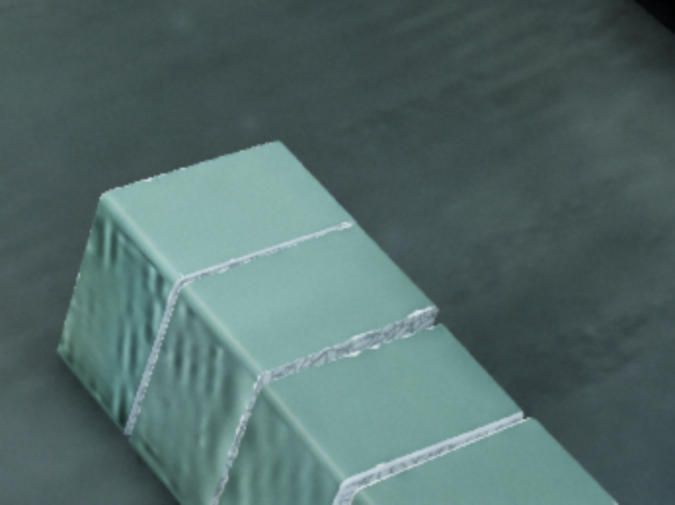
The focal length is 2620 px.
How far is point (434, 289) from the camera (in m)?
0.476
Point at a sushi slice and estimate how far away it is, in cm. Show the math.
Pixel: (112, 299)
Edge pixels: (64, 362), (290, 152)
Span in the image = sqrt((290 - 64)^2 + (362 - 152)^2) = 309 px
True span: about 5.1 cm
Distance from the camera = focal length * true span / span in the image = 2620 * 5.1 / 309 = 43.2 cm
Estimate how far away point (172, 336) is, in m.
0.407
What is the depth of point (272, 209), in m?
0.420
